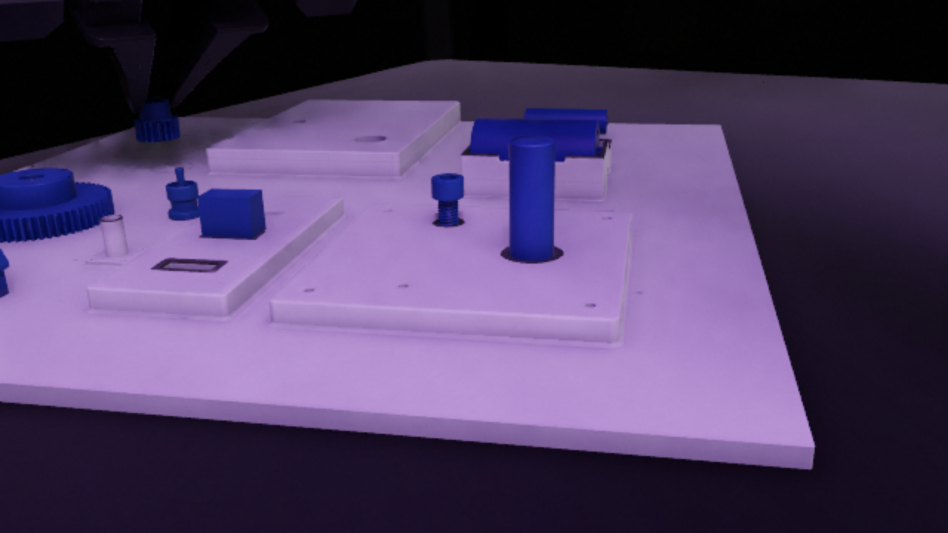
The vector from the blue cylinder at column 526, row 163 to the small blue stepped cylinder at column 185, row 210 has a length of 0.17 m.
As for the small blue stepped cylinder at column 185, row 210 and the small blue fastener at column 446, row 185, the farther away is the small blue stepped cylinder.
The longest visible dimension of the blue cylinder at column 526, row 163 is 0.04 m.
